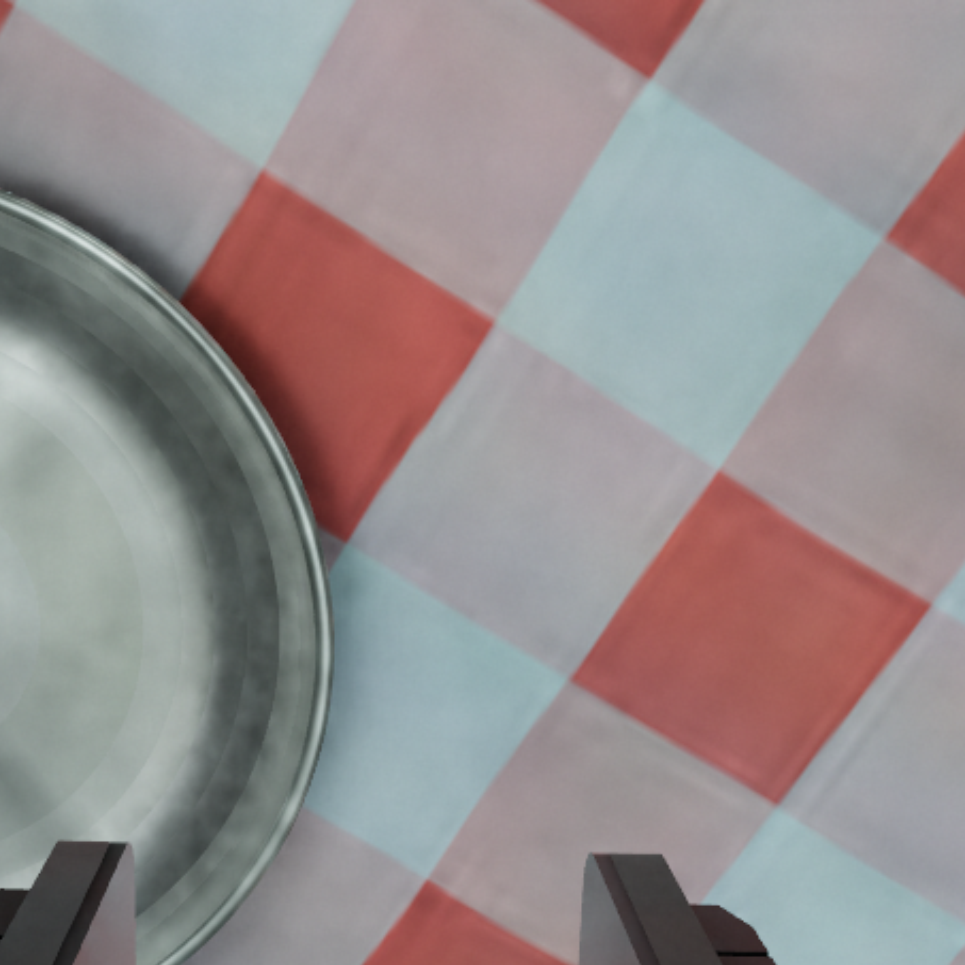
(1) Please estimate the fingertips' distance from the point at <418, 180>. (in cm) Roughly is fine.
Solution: 12 cm
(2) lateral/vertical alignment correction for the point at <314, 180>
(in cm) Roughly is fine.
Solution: left 1 cm, up 8 cm
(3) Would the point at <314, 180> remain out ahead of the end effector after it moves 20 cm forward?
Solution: no
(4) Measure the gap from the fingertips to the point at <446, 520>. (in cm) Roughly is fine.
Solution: 11 cm
